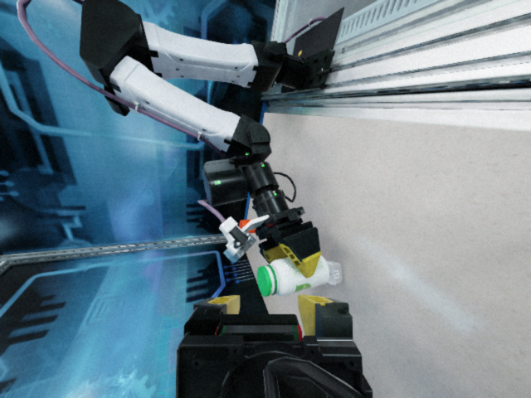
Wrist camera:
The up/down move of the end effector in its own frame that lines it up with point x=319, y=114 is 34 cm up.
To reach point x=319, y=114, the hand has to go right.
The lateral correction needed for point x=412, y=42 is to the right.
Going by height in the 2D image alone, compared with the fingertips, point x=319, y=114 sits higher.
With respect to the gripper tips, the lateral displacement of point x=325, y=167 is 13 cm right.
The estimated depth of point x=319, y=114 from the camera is 42 cm.
